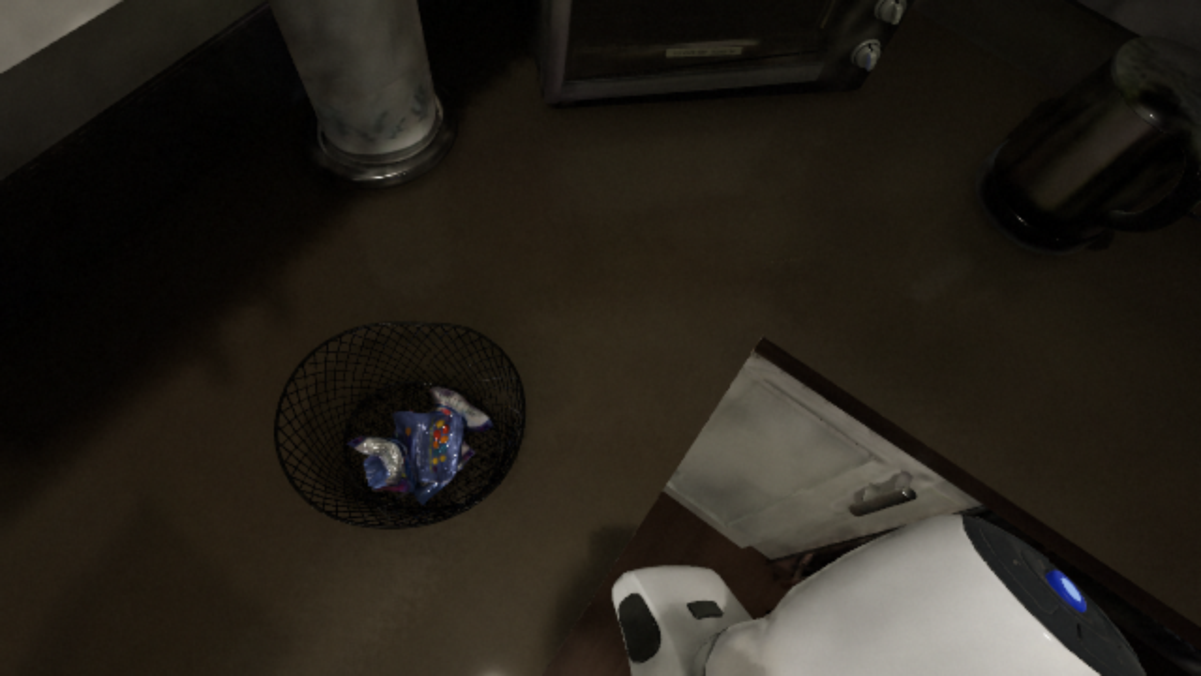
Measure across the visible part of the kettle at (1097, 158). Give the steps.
Real size ≈ 19.5 cm
Opposite edges: (1097, 67), (1097, 234)
Size in the image = 234 - 67 = 167 px
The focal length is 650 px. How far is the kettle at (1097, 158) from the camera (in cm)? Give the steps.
Distance = focal length · real size / size in the image = 650 · 19.5 / 167 = 75.9 cm
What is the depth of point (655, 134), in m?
0.832
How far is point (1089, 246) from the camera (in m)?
0.847
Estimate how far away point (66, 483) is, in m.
0.585
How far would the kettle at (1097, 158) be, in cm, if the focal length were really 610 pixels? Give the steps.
Distance = focal length · real size / size in the image = 610 · 19.5 / 167 = 71.2 cm
